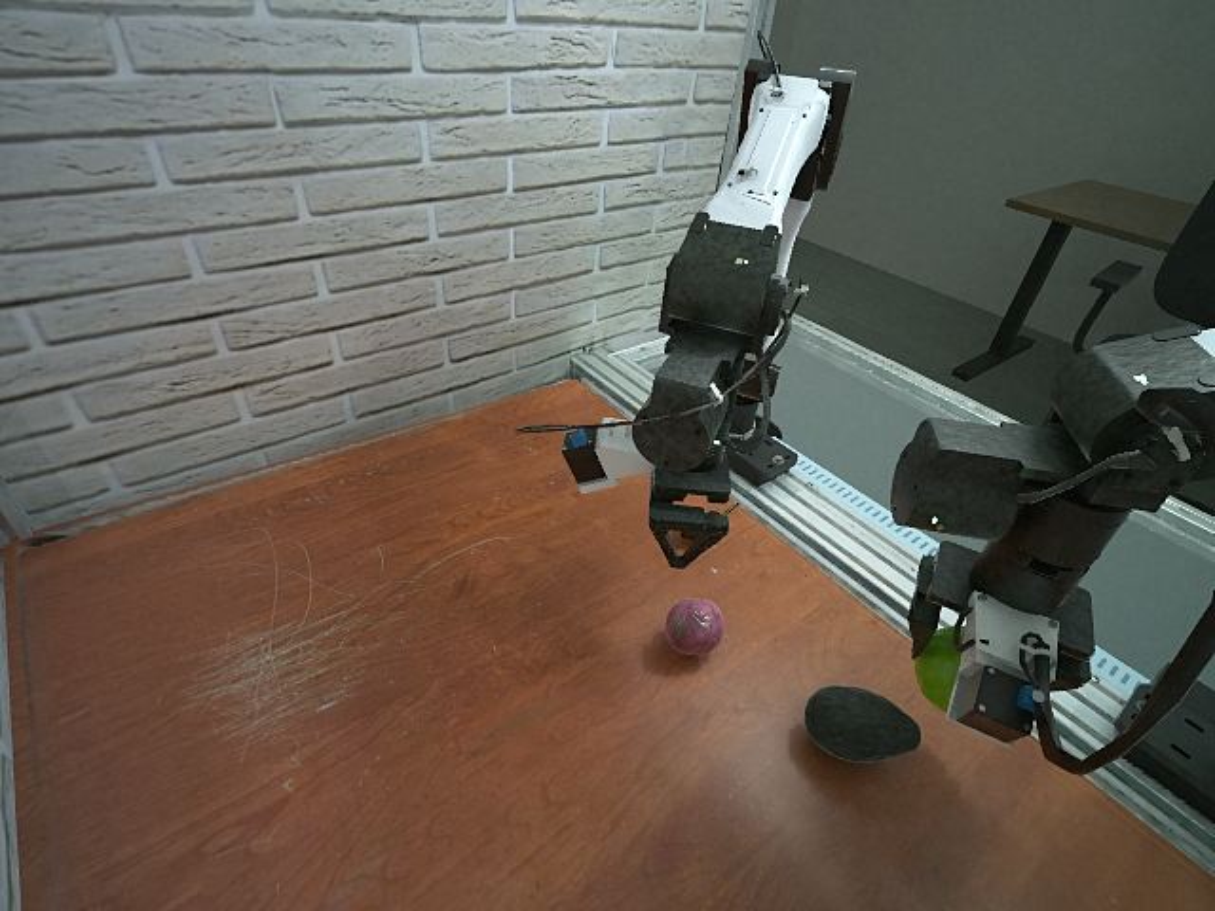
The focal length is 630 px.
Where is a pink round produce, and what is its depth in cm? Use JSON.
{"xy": [684, 629], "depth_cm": 57.8}
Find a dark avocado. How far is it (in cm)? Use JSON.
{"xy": [857, 716], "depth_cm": 51.2}
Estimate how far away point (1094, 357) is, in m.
0.367
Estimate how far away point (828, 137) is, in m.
0.564
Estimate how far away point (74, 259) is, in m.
0.594
